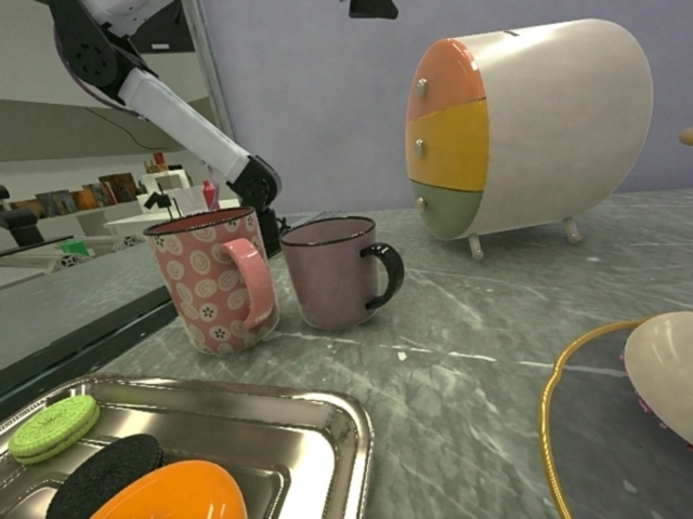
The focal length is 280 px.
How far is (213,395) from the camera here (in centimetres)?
18.4

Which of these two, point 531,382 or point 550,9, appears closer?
point 531,382

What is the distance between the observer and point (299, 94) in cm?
70.4

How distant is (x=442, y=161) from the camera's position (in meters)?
0.321

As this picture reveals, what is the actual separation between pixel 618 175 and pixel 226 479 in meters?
0.423

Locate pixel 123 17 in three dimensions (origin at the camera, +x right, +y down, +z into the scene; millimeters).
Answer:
(-310, -337, 384)

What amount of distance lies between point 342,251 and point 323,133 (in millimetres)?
599

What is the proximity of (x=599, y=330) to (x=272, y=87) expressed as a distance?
2.700ft

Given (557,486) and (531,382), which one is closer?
(557,486)

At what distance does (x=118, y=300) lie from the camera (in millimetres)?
395

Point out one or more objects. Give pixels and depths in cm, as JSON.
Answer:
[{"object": "green cookie", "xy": [53, 421], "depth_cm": 17.8}, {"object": "purple mug", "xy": [329, 253], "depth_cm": 21.6}]

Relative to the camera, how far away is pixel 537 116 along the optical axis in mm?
256

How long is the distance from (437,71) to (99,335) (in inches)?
18.72

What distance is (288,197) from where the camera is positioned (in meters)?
0.828

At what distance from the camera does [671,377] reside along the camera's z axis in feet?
0.386

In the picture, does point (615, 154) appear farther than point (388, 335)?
Yes

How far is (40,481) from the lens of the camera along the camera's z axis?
0.505 ft

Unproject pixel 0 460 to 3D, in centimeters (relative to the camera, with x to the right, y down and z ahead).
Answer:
(-21.6, 12.5, 17.2)
